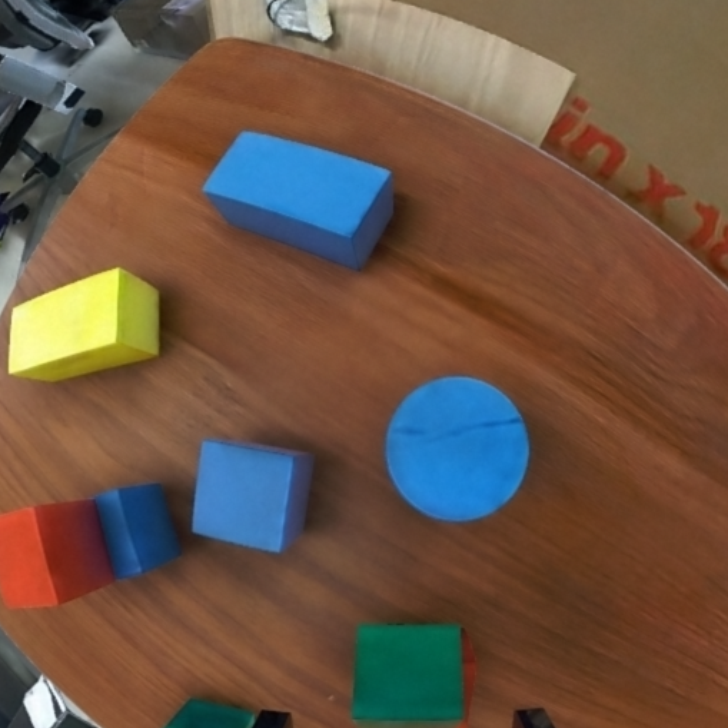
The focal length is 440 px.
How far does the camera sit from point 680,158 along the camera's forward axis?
13.8 centimetres

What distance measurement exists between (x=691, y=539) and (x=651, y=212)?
148 mm

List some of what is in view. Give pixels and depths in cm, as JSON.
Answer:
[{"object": "blue cylinder", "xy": [476, 438], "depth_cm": 8.5}, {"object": "blue rectangular block", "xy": [281, 190], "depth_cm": 13.7}, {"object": "yellow rectangular block", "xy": [110, 325], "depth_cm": 13.3}, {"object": "green block", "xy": [405, 668], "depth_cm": 9.6}, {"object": "blue cube", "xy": [235, 499], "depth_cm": 11.9}]

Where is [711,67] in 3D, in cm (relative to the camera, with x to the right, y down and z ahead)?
(12.1, -11.7, 10.0)

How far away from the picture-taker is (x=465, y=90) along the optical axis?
181mm

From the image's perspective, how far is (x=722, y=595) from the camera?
12.1 cm

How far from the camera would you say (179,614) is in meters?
0.142

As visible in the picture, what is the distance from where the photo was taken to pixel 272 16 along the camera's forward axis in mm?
188

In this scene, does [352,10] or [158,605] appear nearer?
[158,605]

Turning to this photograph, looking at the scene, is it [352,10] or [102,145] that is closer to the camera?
[352,10]

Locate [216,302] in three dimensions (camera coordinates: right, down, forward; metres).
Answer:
(-0.057, -0.025, 0.163)

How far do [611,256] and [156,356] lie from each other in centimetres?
18.3

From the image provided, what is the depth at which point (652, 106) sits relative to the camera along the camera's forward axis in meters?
0.130

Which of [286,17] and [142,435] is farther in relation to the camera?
[286,17]

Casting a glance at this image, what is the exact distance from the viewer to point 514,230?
0.158 meters

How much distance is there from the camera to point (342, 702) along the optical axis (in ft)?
0.425

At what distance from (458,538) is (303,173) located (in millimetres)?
134

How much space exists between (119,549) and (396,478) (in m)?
0.101
